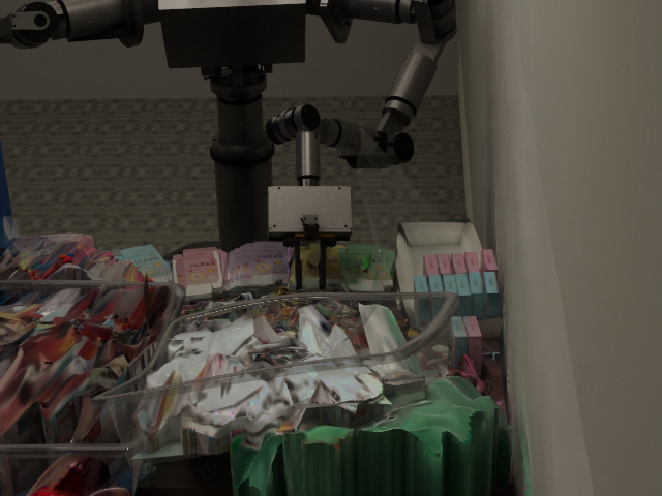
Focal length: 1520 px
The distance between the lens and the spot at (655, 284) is 0.90 m.
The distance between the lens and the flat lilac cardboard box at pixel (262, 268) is 2.71 m.
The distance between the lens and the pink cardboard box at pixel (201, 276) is 2.70 m.
